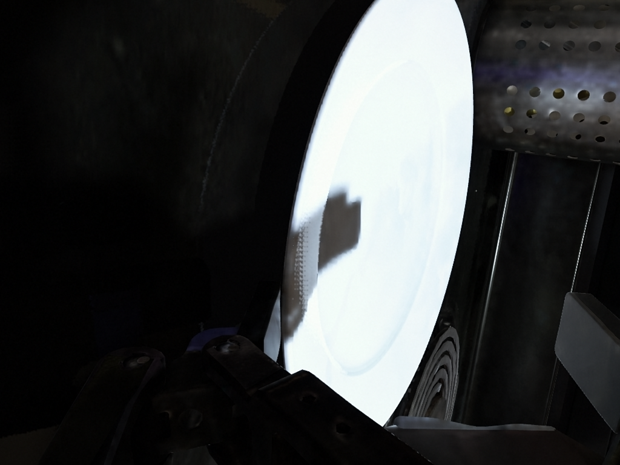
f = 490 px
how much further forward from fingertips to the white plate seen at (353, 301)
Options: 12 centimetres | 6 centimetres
6 centimetres
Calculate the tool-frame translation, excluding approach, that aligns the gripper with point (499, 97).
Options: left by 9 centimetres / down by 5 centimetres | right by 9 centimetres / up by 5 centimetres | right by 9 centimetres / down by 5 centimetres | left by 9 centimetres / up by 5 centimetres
right by 9 centimetres / up by 5 centimetres
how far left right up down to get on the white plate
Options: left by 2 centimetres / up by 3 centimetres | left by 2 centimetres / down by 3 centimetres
left by 2 centimetres / down by 3 centimetres
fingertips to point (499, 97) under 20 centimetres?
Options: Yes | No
No
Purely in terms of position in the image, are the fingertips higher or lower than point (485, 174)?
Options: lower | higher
lower
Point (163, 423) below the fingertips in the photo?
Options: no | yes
yes
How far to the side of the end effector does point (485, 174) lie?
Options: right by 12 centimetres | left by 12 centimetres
right by 12 centimetres
